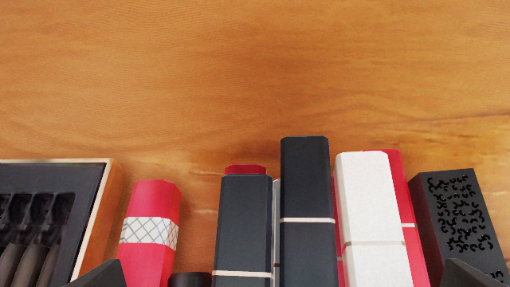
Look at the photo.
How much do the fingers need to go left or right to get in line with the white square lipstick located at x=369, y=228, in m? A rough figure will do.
Right 0.03m
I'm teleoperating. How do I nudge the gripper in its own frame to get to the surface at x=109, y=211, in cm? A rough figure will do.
Left 8cm, then down 2cm, then forward 6cm
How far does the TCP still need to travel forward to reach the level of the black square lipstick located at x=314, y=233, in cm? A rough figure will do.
2cm
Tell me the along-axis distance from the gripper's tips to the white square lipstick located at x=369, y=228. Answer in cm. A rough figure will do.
2cm
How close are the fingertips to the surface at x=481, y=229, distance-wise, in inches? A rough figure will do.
3in
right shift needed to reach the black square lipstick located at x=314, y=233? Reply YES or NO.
YES
